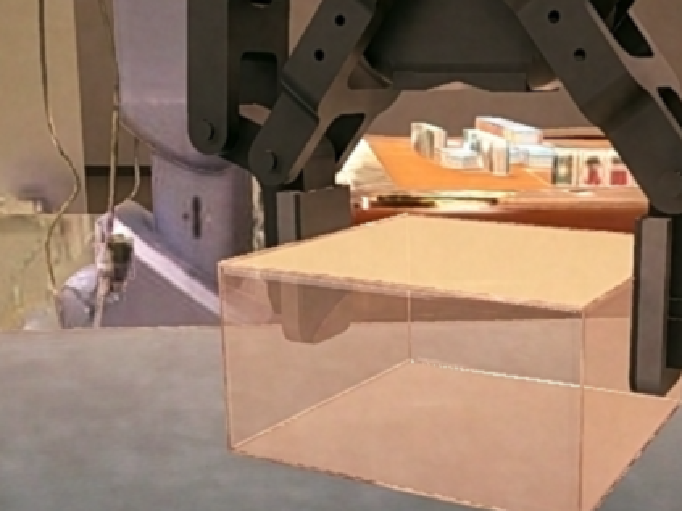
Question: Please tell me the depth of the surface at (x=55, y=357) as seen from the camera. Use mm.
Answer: 454 mm.

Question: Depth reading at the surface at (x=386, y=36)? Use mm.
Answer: 212 mm.

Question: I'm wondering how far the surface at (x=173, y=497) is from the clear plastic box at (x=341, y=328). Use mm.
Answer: 135 mm.

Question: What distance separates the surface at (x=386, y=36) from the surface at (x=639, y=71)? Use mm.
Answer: 56 mm.

